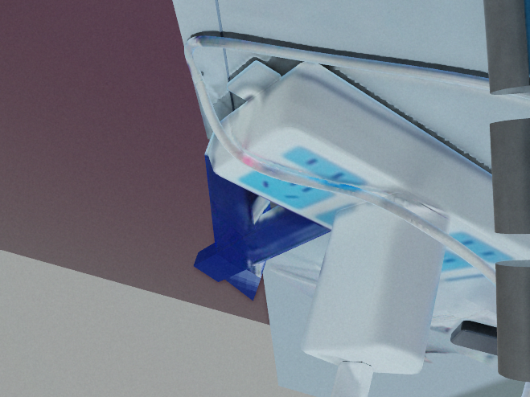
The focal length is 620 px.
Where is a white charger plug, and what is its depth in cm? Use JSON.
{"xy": [368, 260], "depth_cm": 24.1}
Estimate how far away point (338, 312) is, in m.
0.243
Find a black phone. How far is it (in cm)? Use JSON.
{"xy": [467, 331], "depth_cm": 48.6}
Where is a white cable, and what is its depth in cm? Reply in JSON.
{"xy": [229, 43], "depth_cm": 22.7}
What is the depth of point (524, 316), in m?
0.130
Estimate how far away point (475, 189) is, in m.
0.260
